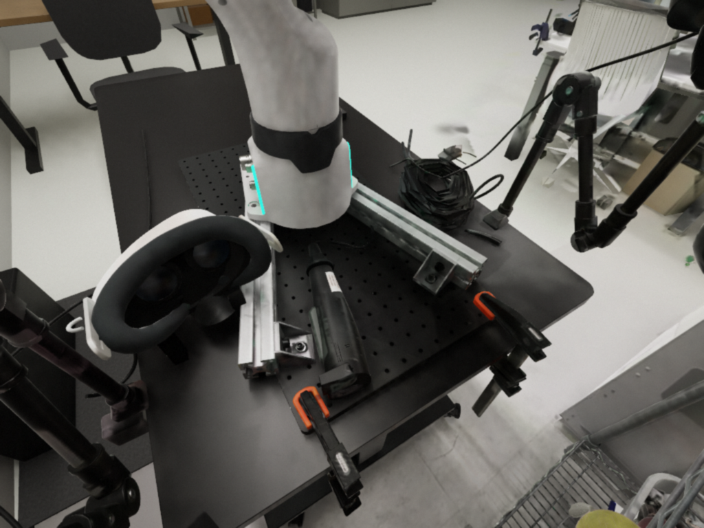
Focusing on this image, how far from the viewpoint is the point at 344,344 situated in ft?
1.20

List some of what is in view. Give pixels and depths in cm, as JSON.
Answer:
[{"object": "black cylinder", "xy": [348, 355], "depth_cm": 35.7}]

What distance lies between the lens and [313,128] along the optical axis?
390 millimetres

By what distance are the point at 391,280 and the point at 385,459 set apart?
0.79m

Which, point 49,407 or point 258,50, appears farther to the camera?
point 258,50

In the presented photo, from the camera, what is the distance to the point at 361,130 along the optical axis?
807 millimetres

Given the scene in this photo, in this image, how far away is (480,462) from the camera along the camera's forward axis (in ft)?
3.33

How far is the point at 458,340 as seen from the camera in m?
0.42

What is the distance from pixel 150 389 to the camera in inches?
14.98

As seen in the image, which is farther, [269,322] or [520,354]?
[520,354]

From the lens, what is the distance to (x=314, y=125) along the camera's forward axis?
1.276 ft

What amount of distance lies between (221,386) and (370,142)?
1.990 ft

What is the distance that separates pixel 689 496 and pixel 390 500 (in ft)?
2.56

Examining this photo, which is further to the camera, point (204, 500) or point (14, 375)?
point (204, 500)

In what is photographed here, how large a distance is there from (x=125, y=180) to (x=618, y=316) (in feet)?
5.78

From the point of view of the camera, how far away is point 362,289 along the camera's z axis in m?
0.47

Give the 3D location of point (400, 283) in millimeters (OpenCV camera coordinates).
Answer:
(70, 28, 475)

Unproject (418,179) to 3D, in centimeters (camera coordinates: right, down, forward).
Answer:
(12.4, -15.8, 61.4)
